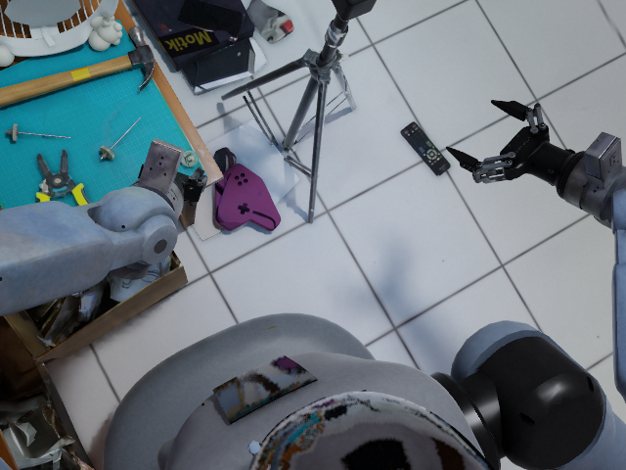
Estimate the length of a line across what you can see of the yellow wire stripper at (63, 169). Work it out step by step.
Real size ≈ 7.6 cm
Endpoints: (63, 150), (63, 196)
Apparent size = 196 − 150 = 46 px
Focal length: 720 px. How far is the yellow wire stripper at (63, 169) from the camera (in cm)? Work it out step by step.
Distance from the camera = focal length × real size ÷ apparent size = 720 × 7.6 ÷ 46 = 119.0 cm
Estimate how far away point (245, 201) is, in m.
1.579
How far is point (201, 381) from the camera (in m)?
1.284
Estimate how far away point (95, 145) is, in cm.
116.2
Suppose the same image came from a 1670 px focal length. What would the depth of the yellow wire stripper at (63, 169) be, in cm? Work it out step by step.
Distance from the camera = focal length × real size ÷ apparent size = 1670 × 7.6 ÷ 46 = 275.9 cm
